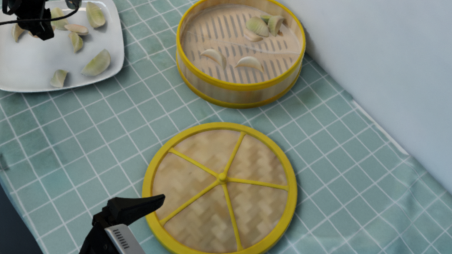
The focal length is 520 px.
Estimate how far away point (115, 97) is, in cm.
97.4
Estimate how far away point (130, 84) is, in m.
0.999
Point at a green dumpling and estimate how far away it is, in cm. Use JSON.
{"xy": [97, 63], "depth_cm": 98.9}
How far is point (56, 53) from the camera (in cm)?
101.5
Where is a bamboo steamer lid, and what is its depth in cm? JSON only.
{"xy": [220, 166], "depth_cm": 87.3}
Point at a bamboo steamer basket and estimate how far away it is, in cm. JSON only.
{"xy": [235, 100], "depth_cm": 97.9}
